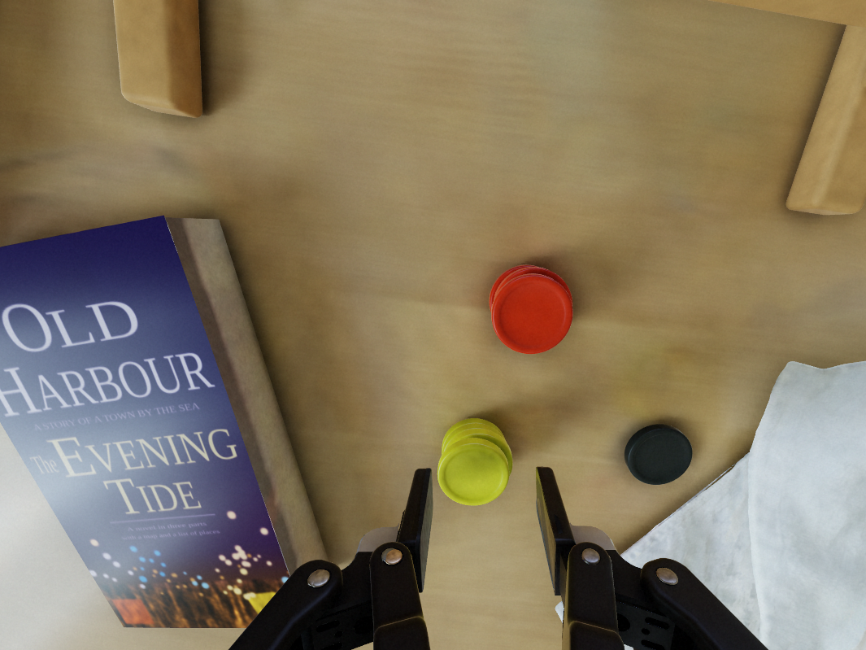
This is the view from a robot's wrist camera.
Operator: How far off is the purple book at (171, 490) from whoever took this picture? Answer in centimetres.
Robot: 15.6 cm
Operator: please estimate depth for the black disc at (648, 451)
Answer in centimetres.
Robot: 17.8 cm
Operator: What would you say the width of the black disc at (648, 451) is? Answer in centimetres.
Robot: 3.1 cm
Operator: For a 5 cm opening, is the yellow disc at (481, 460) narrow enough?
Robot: yep
